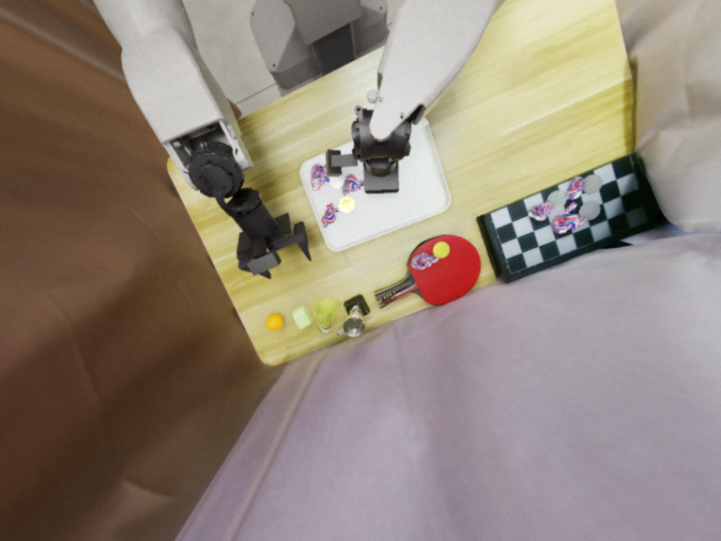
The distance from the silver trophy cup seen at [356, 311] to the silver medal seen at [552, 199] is 20 inches.
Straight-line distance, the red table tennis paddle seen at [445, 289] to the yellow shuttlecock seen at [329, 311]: 12 inches.
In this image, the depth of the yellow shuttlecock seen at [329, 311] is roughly 25 inches.
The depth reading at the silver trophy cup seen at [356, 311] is 23 inches.
